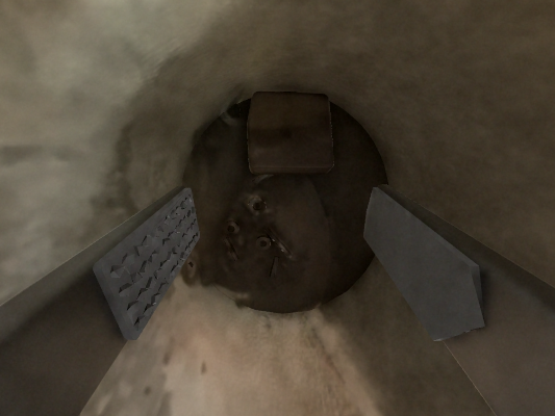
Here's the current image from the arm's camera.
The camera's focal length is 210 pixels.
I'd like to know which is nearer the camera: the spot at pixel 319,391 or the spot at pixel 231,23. The spot at pixel 231,23 is nearer.
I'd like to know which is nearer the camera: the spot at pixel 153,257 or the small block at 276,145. The spot at pixel 153,257 is nearer.
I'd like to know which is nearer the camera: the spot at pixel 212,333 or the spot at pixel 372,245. The spot at pixel 372,245 is nearer.
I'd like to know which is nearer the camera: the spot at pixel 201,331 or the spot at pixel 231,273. The spot at pixel 201,331 is nearer.
